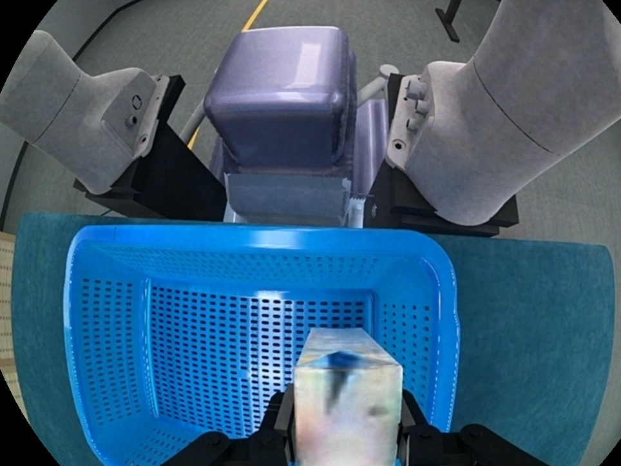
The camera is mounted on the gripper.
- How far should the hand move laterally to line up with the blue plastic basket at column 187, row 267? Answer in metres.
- left: 0.131 m
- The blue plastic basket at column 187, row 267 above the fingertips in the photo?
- yes
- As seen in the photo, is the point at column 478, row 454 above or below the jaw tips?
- below
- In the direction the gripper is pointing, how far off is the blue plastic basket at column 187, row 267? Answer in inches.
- 3.5 in
